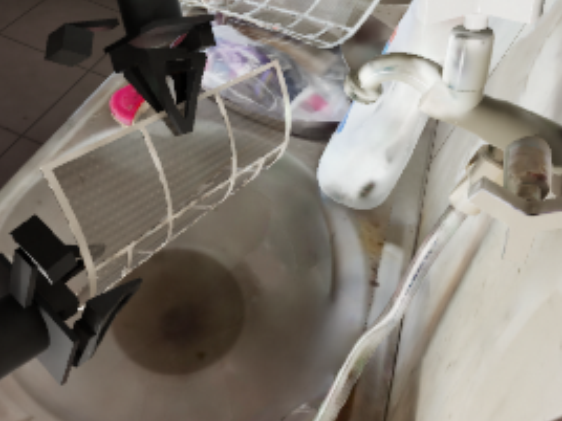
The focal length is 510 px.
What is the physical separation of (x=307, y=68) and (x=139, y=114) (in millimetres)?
265

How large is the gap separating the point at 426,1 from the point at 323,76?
554 millimetres

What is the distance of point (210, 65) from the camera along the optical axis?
0.76m

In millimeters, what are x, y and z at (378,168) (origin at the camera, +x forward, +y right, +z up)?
(649, 122, 56)

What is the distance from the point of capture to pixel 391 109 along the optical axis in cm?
60.5

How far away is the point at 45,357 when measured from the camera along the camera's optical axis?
0.43 meters

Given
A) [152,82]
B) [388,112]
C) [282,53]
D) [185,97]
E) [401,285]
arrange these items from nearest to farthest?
[401,285] → [152,82] → [185,97] → [388,112] → [282,53]

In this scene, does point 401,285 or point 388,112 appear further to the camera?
point 388,112

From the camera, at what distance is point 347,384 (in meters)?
0.42

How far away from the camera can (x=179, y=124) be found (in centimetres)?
48.6

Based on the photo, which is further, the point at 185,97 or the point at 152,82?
the point at 185,97

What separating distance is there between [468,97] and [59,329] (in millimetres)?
333

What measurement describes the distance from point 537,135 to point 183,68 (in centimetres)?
31.5

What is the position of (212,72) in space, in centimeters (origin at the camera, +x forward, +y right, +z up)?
(76.2, -10.3, 21.3)

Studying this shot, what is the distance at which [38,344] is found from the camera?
1.322 ft

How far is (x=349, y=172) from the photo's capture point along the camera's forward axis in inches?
26.30

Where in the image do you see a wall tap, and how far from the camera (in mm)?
[449,93], 289 mm

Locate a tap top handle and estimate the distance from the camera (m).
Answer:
(458, 1), 0.251 m

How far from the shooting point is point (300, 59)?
79.1cm
